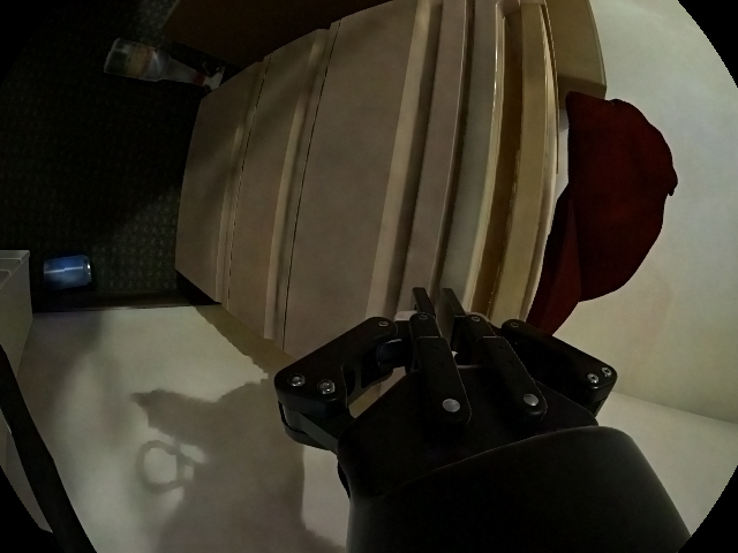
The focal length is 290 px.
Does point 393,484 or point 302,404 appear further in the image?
point 302,404

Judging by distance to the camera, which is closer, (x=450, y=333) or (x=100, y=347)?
(x=450, y=333)

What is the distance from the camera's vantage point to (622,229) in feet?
0.443

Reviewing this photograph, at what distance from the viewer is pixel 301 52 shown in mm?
269

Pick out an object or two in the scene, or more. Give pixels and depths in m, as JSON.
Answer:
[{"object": "dark red cap", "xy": [608, 221], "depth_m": 0.141}, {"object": "drawer", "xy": [283, 93], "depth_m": 0.287}, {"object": "blue can", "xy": [67, 266], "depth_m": 0.345}, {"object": "bottle", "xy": [133, 55], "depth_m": 0.322}]

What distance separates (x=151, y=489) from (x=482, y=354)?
0.269 m

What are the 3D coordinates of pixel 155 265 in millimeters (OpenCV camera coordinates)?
(-528, -27, 567)

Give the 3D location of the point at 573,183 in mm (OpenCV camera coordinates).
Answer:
(136, -62, 149)

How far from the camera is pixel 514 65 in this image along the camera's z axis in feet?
0.677

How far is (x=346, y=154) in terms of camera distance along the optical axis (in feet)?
0.758

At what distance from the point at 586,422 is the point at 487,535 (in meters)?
0.065

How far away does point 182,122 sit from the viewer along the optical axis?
0.523 metres

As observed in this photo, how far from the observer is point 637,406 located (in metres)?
0.402

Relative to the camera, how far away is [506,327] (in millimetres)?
115

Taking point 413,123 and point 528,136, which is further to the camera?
point 413,123

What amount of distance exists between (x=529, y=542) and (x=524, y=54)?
0.264 meters

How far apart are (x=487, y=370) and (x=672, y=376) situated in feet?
2.614

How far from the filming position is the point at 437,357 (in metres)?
0.088
